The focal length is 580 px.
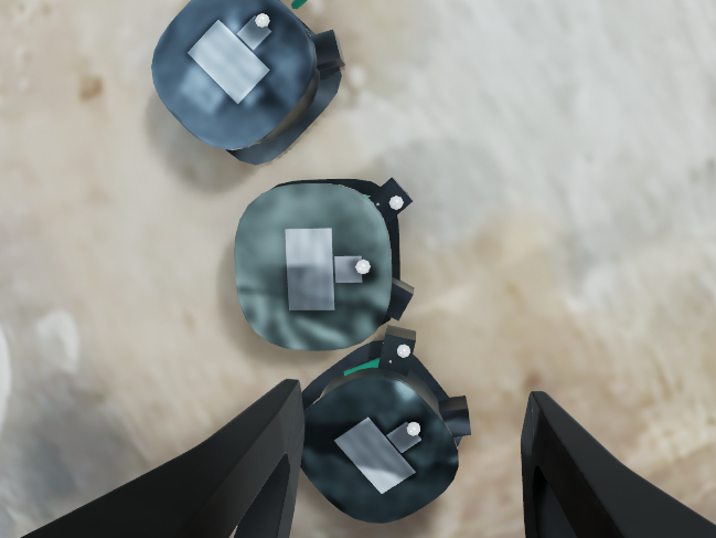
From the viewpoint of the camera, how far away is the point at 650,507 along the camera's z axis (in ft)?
0.198

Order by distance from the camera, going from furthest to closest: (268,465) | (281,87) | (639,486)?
1. (281,87)
2. (268,465)
3. (639,486)

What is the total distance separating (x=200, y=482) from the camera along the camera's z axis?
2.68 inches

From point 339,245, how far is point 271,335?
24 millimetres

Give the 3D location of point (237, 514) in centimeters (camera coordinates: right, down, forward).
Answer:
(-1.7, 3.4, 7.5)

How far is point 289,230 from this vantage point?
11.6 cm

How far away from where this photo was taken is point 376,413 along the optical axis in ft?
0.393

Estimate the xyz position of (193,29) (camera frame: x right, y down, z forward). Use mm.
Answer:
(-36, -50, 113)

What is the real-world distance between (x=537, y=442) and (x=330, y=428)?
45 mm

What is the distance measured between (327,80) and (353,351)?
64 millimetres

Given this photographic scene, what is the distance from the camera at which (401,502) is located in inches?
4.83

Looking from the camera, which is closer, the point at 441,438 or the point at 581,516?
the point at 581,516

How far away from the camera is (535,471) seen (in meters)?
0.097

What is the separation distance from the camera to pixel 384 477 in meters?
0.122

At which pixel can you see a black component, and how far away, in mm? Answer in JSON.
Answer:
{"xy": [241, 99], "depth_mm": 113}

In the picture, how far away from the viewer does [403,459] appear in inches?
4.74
